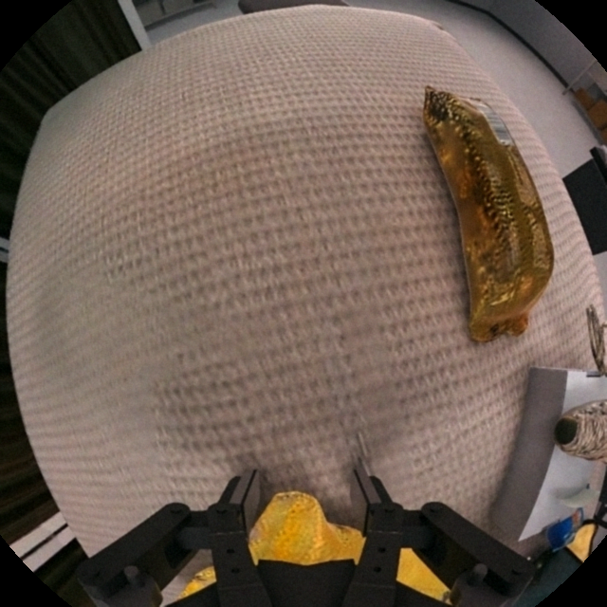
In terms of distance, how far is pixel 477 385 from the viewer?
0.453ft

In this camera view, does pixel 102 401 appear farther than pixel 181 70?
No

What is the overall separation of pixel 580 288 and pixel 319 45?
347 millimetres

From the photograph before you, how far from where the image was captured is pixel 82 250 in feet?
0.481

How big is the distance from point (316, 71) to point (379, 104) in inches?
2.64

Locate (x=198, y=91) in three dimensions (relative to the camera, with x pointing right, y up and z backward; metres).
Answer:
(-0.092, 0.185, -0.164)

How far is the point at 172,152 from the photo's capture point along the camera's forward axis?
0.155 metres

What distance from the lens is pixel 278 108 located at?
0.161m

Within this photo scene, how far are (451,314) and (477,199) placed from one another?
0.071 m

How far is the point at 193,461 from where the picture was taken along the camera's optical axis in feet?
0.429

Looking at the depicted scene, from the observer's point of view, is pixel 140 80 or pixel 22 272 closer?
pixel 22 272

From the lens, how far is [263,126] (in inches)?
6.20

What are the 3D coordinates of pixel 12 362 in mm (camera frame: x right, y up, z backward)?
(-276, -56, -133)

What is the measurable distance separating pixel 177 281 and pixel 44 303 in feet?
0.455

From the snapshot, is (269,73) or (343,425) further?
(269,73)

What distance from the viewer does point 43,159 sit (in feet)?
0.525

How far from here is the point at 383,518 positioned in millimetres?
75
